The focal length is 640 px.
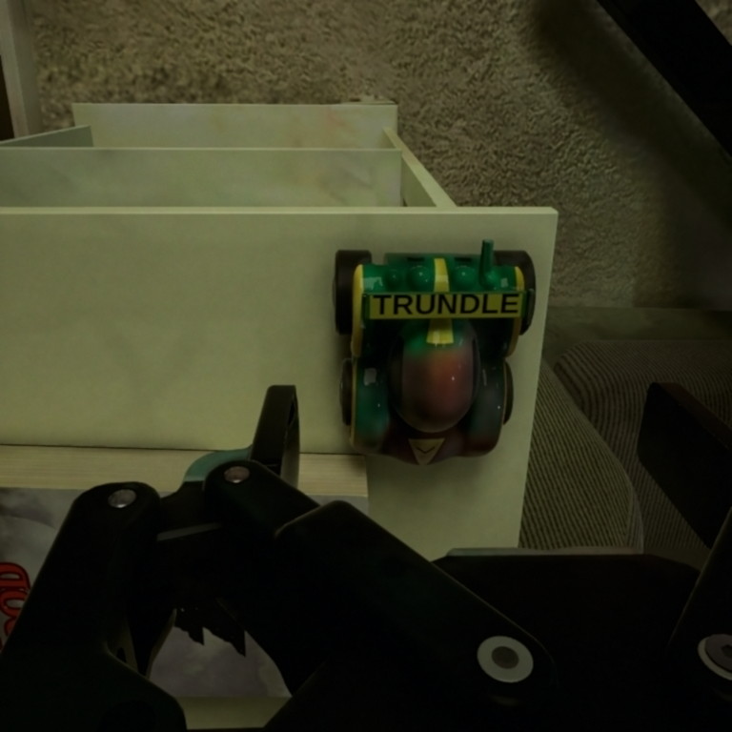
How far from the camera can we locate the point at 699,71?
78.8 centimetres

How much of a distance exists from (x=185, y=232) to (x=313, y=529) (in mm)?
159

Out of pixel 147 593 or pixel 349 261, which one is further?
pixel 349 261

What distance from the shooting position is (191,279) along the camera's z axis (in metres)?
0.23

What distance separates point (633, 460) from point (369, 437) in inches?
22.83

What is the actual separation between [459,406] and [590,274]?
88.6 centimetres

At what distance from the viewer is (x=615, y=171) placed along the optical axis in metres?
0.95

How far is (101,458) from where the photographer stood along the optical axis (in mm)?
248

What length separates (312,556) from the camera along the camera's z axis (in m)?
0.09

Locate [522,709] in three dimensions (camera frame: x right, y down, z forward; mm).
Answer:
(16, 35, 66)

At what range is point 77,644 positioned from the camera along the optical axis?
78 millimetres

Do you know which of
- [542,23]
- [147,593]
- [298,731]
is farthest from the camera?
[542,23]

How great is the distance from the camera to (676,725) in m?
0.07

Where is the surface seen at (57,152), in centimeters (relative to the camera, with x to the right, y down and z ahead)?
(-25.9, -17.9, 54.1)

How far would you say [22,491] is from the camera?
0.740 feet

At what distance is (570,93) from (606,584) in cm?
94.3

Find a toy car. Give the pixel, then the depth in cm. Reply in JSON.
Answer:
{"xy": [449, 324], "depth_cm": 19.5}

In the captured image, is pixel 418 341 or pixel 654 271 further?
pixel 654 271
